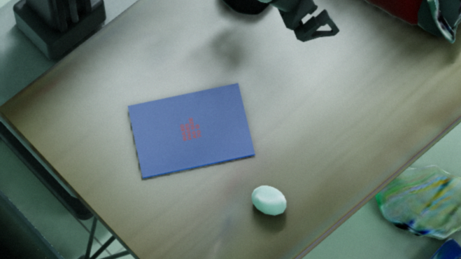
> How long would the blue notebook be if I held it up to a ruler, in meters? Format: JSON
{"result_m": 0.21}
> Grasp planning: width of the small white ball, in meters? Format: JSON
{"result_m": 0.07}
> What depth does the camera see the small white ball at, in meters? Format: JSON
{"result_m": 3.87}
